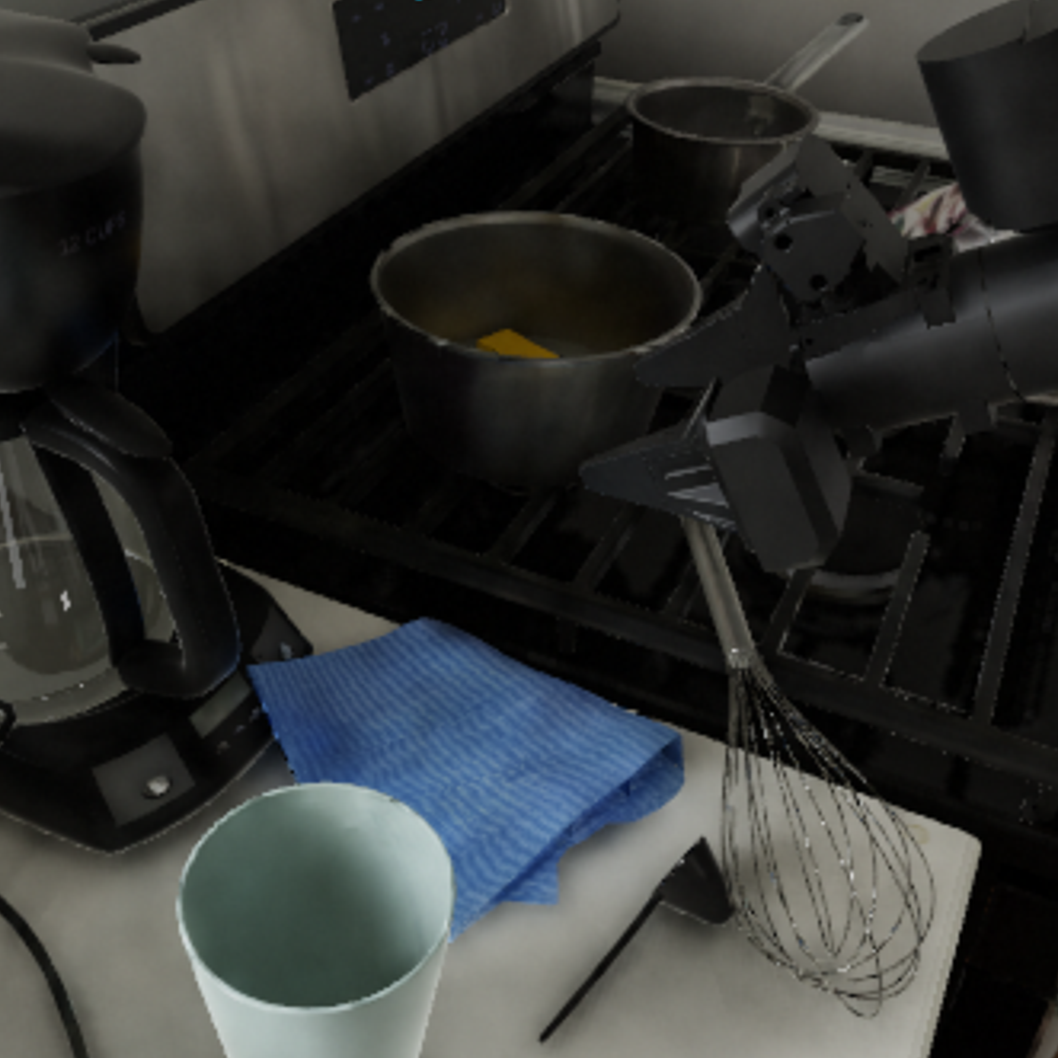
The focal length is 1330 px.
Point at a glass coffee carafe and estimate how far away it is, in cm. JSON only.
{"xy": [84, 573], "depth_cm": 58.1}
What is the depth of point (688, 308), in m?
0.775
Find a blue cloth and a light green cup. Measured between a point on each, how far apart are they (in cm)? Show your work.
Blue cloth: at (541, 778), depth ≈ 62.5 cm
Light green cup: at (365, 931), depth ≈ 48.7 cm
Offset across the image ≈ 7.8 cm
Depth offset = 62.5 − 48.7 = 13.8 cm
Total distance = √(offset across the image² + depth offset²) = √(7.8² + 13.8²) = 15.9 cm
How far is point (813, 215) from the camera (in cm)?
43.5
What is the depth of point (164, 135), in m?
0.742
